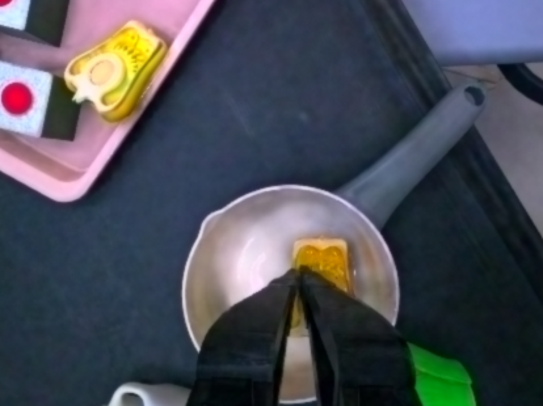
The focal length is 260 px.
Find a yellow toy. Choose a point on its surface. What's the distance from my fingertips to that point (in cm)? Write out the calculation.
Where the fingertips would meet: at (298, 274), depth: about 14.7 cm
Yellow toy: at (113, 83), depth: about 14.4 cm
Forward = object depth - fingertip depth = 14.4 - 14.7 = -0.3 cm
Right of the fingertips: about -10.4 cm
Down from the fingertips: about -10.8 cm
Distance = sqrt(forward^2 + right^2 + down^2) = sqrt((-0.3)^2 + (-10.4)^2 + (-10.8)^2) = 15.0 cm
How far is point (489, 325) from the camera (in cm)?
16.6
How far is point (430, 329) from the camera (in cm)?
16.8
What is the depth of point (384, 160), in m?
0.137
